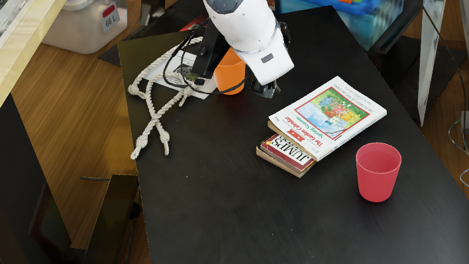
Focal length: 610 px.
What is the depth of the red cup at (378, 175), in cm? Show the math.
Actual size ≈ 10.3 cm
Edge pixels: (378, 142), (378, 202)
Apparent size = 202 − 142 = 60 px
Distance from the camera = focal length × actual size / apparent size = 610 × 10.3 / 60 = 104.7 cm
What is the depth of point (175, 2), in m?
2.525
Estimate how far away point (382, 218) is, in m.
1.037
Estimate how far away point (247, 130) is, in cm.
121.9
